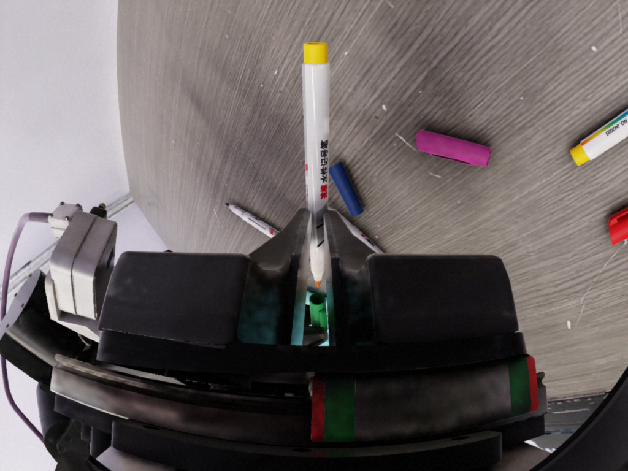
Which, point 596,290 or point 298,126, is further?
point 298,126

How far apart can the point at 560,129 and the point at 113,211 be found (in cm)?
98.2

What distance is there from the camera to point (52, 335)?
0.468ft

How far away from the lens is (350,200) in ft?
0.715

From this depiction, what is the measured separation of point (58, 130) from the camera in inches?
16.49

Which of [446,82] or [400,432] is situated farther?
[446,82]

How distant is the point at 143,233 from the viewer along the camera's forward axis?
823 mm

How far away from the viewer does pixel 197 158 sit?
36.1 cm

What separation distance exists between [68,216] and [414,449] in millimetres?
192

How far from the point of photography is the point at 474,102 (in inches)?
5.20

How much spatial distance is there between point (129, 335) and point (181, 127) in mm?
376

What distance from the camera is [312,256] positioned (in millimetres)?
163

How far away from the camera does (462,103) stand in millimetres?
137

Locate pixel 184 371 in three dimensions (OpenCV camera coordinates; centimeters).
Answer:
(-1.9, 2.0, 3.8)

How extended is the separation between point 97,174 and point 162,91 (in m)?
0.466

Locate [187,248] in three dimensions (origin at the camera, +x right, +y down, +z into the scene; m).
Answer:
(-0.273, 0.029, 0.619)

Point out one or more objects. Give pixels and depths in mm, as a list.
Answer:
- green pen cap (317, 297): 203 mm
- purple pen cap (444, 146): 147 mm
- blue pen cap (342, 178): 212 mm
- white pen (319, 155): 121 mm

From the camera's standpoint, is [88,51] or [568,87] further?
[88,51]
